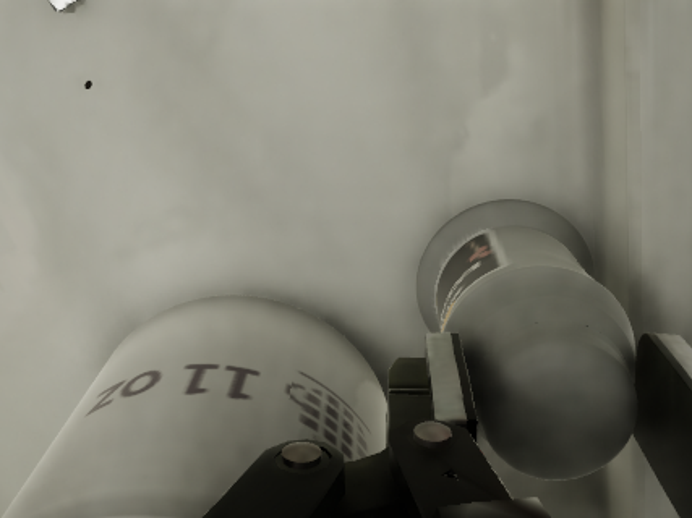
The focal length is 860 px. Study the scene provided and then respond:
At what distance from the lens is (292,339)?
0.20m

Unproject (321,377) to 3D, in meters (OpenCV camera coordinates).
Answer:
(-0.005, 0.027, 0.192)

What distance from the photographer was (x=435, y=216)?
21.2 cm

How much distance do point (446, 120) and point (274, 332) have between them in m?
0.07

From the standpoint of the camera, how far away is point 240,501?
10.8cm

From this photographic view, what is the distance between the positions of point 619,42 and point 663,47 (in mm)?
11

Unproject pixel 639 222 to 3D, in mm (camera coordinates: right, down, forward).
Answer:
(64, -8, 187)

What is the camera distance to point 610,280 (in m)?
0.21

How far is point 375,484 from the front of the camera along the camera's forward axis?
11.9cm

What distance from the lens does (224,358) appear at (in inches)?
7.24

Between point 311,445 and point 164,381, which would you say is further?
point 164,381

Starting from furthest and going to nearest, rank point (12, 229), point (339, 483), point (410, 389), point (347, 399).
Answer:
point (12, 229) > point (347, 399) > point (410, 389) > point (339, 483)

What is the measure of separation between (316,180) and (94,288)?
0.211 ft

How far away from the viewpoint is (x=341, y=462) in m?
0.12

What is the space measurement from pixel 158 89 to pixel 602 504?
0.16 meters

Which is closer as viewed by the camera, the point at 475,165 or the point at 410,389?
the point at 410,389

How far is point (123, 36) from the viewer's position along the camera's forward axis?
200mm
